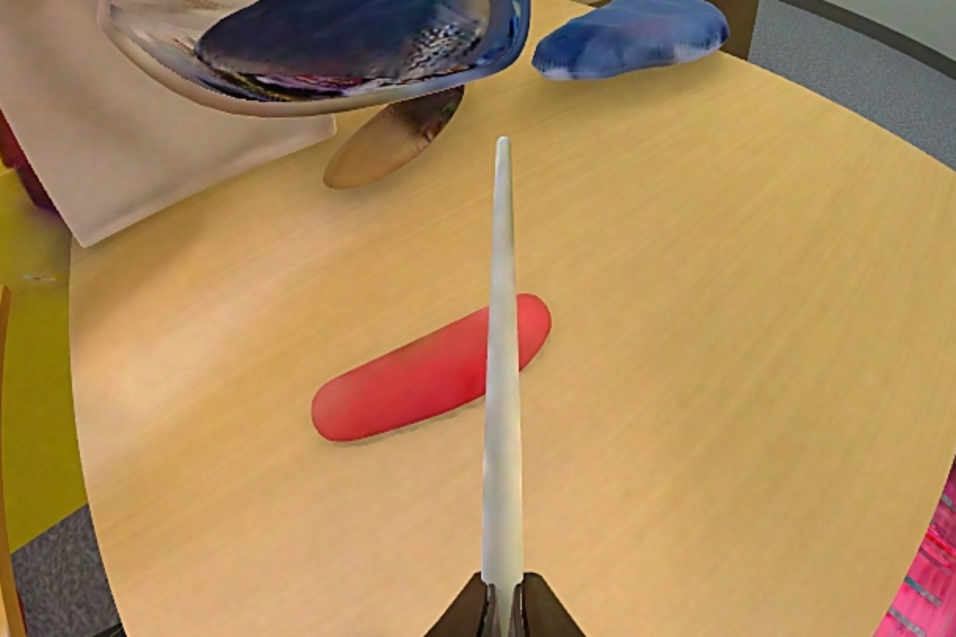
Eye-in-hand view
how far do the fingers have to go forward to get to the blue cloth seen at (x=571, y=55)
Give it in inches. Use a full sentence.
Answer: The forward distance from the fingertips along the gripper's axis to the blue cloth seen at (x=571, y=55) is 10.0in.
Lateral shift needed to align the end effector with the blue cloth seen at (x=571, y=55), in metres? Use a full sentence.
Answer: The TCP must translate sideways to align with the blue cloth seen at (x=571, y=55), by 0.046m right.
